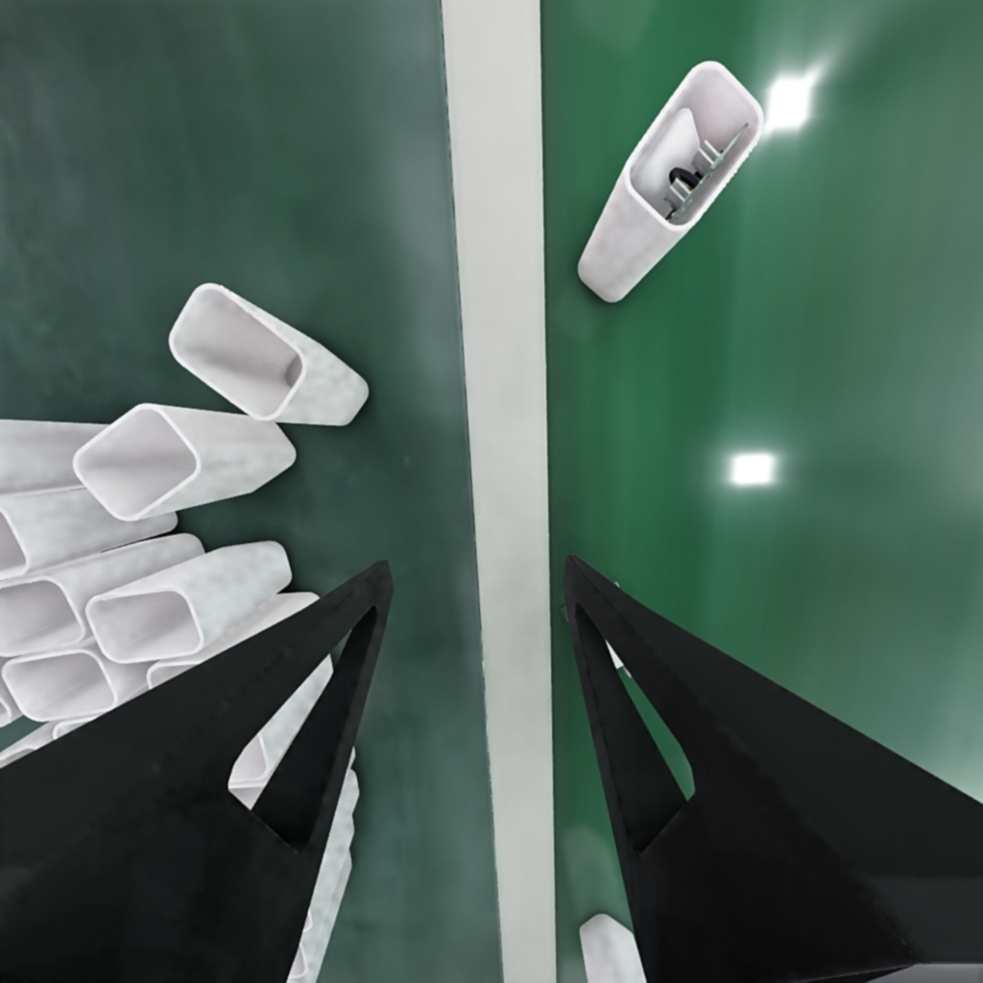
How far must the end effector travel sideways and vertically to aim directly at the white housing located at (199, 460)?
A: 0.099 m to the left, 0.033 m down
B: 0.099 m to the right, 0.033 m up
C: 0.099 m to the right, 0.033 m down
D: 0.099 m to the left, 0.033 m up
D
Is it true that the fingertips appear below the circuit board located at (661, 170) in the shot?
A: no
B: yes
B
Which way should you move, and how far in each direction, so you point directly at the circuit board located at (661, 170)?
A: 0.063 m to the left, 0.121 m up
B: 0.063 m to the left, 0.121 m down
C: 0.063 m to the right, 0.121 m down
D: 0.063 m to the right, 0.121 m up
D
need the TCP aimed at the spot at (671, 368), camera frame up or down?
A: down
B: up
B
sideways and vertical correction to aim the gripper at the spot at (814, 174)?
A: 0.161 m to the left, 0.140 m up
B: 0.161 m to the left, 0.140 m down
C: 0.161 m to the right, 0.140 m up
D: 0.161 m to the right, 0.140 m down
C
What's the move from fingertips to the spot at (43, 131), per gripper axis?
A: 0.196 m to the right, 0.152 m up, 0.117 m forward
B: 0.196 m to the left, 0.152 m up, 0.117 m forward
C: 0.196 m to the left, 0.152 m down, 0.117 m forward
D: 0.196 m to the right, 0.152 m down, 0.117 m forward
B
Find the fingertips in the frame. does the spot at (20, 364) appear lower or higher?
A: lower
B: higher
B
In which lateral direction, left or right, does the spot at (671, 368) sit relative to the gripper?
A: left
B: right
B
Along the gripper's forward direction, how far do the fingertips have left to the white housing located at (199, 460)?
0.021 m.
